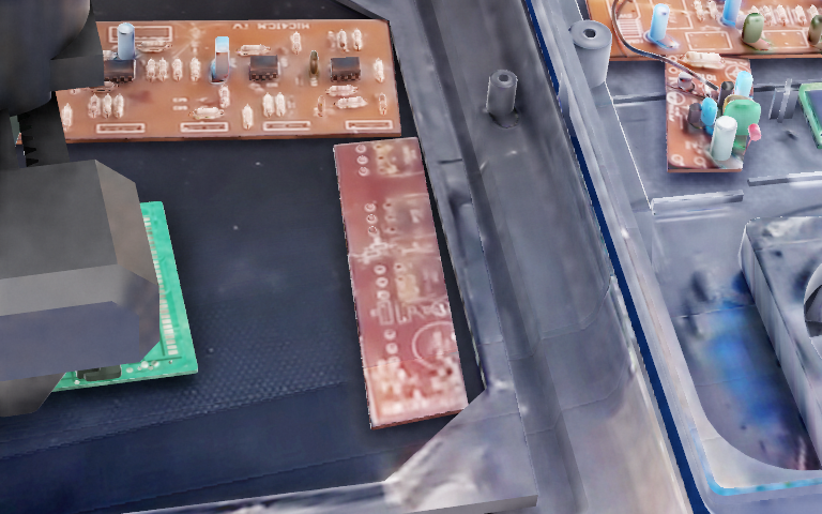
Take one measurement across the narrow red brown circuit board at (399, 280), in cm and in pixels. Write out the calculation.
True span: about 2.7 cm
Edge pixels: (352, 287), (443, 275)
Span in pixels = sqrt((443 - 352)^2 + (287 - 275)^2) = 92 px
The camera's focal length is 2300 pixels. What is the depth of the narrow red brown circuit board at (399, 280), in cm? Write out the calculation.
Distance = focal length * true span / span in pixels = 2300 * 2.7 / 92 = 67.5 cm
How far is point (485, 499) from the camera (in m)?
0.60
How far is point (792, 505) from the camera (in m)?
0.58
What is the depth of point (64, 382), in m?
0.61
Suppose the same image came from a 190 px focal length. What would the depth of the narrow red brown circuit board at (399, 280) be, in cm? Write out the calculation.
Distance = focal length * true span / span in pixels = 190 * 2.7 / 92 = 5.6 cm
